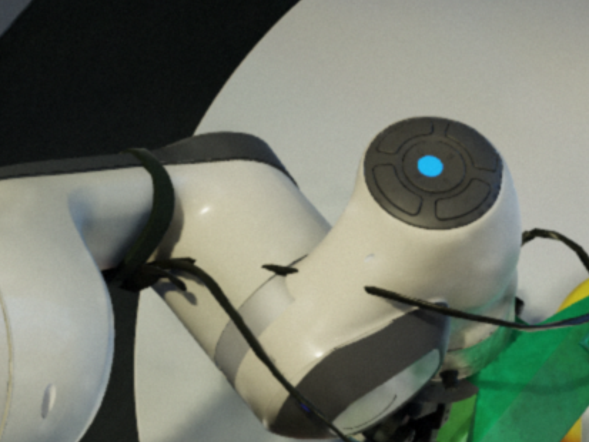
please estimate depth for pixel (474,120)
a) 128 centimeters
b) 205 centimeters
c) 80 centimeters
d) 327 centimeters
a
Pixel (294,64) — depth?
a) 30 centimeters
b) 133 centimeters
c) 49 centimeters
d) 81 centimeters
b
Pick the farther one: pixel (44,124) or pixel (412,271).
a) pixel (412,271)
b) pixel (44,124)
b
From where this photo was taken, how far away is pixel (53,432)?
a) 84 centimeters
b) 52 centimeters
c) 33 centimeters
d) 21 centimeters
b
In terms of distance from the camera, does pixel (177,137) exceed pixel (545,273)?
a) No
b) Yes
b
